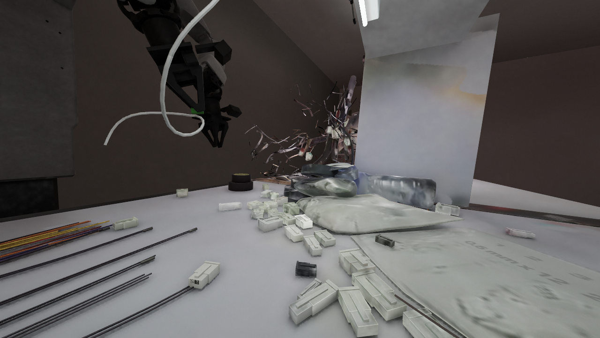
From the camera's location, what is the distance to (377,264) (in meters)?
0.15

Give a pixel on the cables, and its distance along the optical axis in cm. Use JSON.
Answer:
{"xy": [339, 143], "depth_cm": 72.5}

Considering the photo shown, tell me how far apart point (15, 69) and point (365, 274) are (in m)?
0.70

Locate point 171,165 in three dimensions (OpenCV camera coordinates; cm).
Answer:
(-137.5, -3.8, 188.2)

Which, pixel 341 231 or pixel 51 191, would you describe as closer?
pixel 341 231

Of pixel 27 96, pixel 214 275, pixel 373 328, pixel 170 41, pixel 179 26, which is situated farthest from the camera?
pixel 27 96

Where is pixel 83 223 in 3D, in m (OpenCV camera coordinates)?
(-0.258, 0.065, 0.209)

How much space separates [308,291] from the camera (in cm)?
11.4

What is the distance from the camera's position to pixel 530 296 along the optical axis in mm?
121

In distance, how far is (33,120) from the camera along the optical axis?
1.210 ft

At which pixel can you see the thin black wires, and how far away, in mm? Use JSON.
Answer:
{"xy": [38, 289], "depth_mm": 111}

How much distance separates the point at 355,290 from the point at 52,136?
2.201ft

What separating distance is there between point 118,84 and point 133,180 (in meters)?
0.84

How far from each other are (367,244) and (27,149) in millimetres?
671

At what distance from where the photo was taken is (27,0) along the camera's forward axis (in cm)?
35.4

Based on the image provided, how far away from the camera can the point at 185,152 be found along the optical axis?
199.1 cm

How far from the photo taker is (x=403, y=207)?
0.25 meters

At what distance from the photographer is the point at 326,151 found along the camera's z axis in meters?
0.56

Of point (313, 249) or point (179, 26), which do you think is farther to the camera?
point (179, 26)
